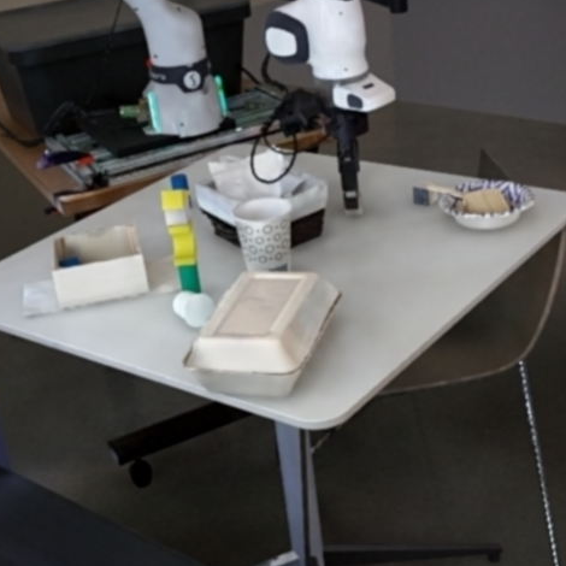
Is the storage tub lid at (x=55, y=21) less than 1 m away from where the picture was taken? No
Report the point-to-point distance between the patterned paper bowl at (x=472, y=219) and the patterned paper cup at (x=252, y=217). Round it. Approximately 0.3 m
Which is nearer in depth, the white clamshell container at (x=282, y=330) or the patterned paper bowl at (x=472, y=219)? The white clamshell container
